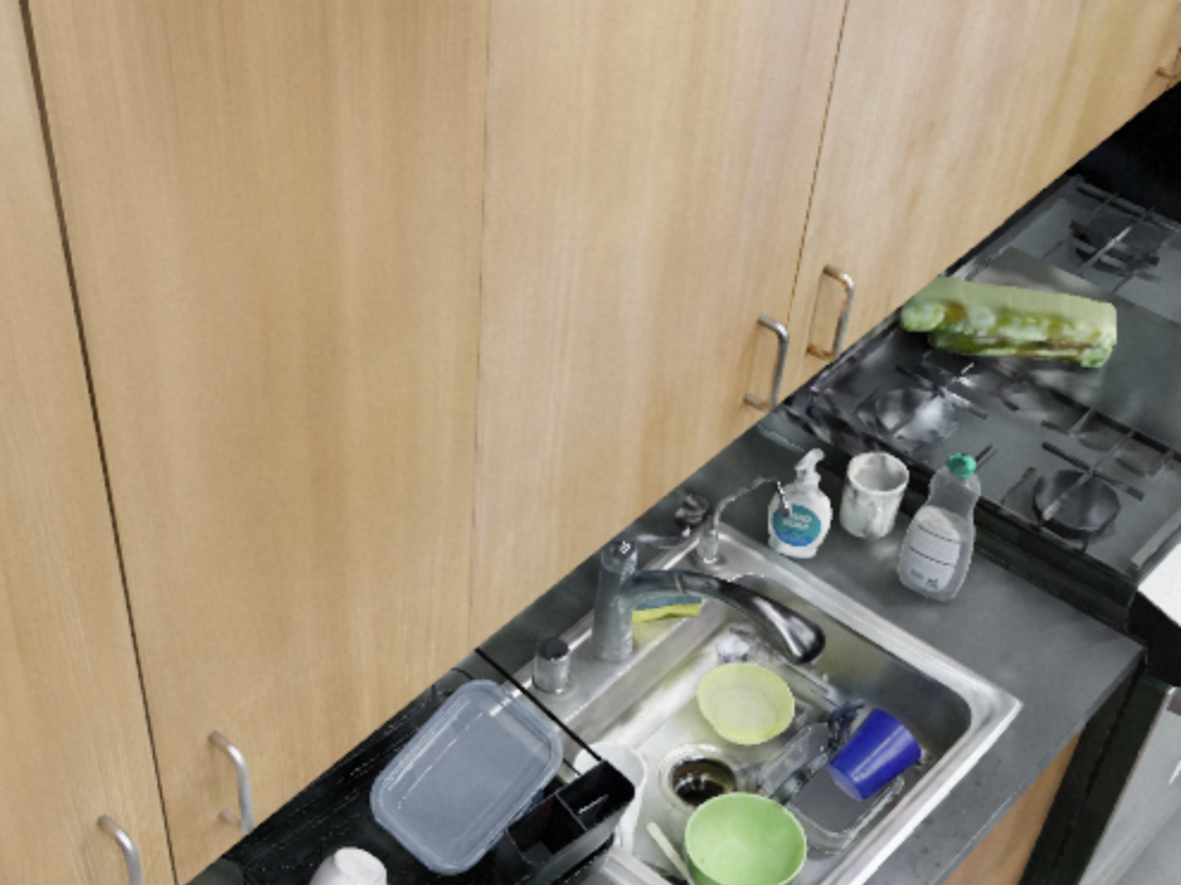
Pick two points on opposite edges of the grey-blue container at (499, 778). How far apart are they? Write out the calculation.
Actual size ~ 20.5 cm
Edges: (405, 846), (531, 708)
Size in pixels = sqrt((531 - 405)**2 + (846 - 708)**2) = 187 px
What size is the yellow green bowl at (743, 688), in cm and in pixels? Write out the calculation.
Actual size ~ 11.8 cm
Edges: (713, 670), (777, 734)
Size in pixels = sqrt((777 - 713)**2 + (734 - 670)**2) = 91 px
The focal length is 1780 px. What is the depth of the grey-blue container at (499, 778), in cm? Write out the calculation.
Depth = focal length * actual size / size in pixels = 1780 * 20.5 / 187 = 195.1 cm
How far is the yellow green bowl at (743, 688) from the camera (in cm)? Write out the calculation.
Depth = focal length * actual size / size in pixels = 1780 * 11.8 / 91 = 230.8 cm
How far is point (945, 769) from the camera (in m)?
2.124
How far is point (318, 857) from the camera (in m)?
2.027
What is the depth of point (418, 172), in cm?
117.0
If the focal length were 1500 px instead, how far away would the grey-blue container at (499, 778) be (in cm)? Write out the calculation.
Depth = focal length * actual size / size in pixels = 1500 * 20.5 / 187 = 164.4 cm
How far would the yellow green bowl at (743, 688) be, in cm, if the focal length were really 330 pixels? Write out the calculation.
Depth = focal length * actual size / size in pixels = 330 * 11.8 / 91 = 42.8 cm
